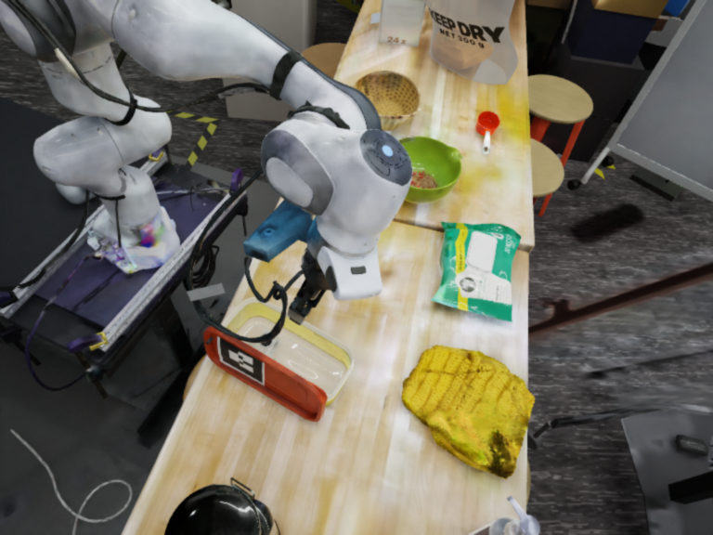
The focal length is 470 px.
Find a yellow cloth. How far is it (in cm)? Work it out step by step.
Pixel: (491, 404)
Opposite edges: (415, 367), (523, 439)
Span in pixels = √((523 - 415)² + (439 - 367)²) = 130 px
Real span ≈ 21.6 cm
Depth = focal length × real span / span in pixels = 470 × 21.6 / 130 = 78.1 cm
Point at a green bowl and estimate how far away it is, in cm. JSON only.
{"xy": [427, 154], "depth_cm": 119.7}
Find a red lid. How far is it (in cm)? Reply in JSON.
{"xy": [298, 397], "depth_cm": 79.6}
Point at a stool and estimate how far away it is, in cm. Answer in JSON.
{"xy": [551, 90], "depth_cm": 210.3}
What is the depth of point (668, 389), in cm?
199.0
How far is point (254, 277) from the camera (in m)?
0.986
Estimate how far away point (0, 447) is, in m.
1.649
